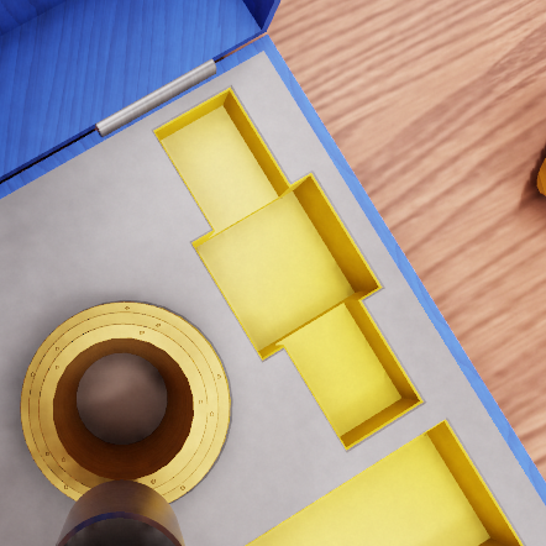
Could you estimate how much farther the spot at (256, 334) is from the camera than the spot at (134, 346) (meters)? -> Close to 0.033 m.
Distance from camera to the spot at (395, 387) minus distance to the hollow cylinder near (101, 394): what is it (meters)? -> 0.028 m more distance.
Which sits closer to the camera, the spot at (465, 309) or the spot at (519, 488), in this frame? -> The closer one is the spot at (519, 488).
What is the depth value of the spot at (436, 195) (meters)? -> About 0.211 m from the camera.
Tell me how far into the scene the spot at (366, 494) sits, measured from the camera. Answer in meters. -> 0.177 m, roughly.
Next, the distance between the hollow cylinder near (101, 394) and the spot at (436, 195). Answer in meters. -> 0.136 m
